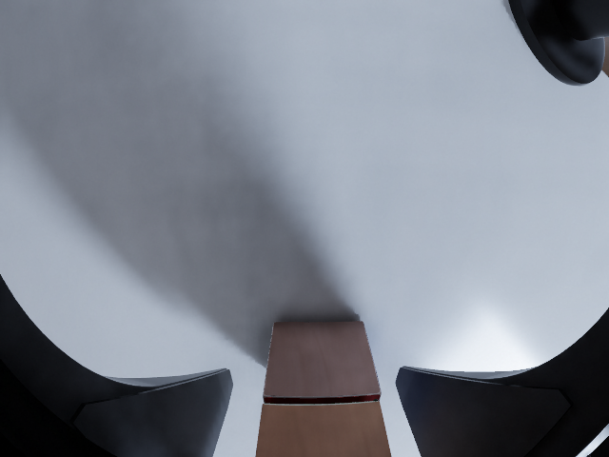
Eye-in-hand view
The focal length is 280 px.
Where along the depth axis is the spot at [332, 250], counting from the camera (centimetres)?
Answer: Estimated at 10.9 centimeters.
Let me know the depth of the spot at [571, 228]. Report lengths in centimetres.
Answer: Close to 10.6 centimeters.
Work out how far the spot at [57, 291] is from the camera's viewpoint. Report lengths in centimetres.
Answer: I'd say 12.1 centimeters.
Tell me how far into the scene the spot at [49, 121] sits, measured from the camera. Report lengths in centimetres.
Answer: It's 8.8 centimeters away.
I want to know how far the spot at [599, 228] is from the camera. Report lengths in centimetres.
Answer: About 10.5 centimeters from the camera.
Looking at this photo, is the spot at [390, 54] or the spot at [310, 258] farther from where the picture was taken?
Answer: The spot at [310, 258] is the farther one.
